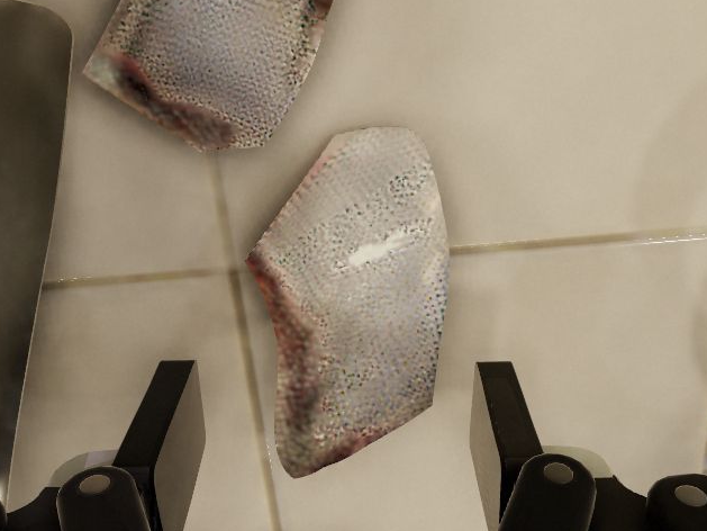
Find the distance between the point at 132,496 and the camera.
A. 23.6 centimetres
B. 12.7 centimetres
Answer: B. 12.7 centimetres
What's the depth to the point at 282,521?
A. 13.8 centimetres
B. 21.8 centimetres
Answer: B. 21.8 centimetres
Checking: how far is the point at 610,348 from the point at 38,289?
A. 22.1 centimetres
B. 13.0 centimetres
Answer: B. 13.0 centimetres
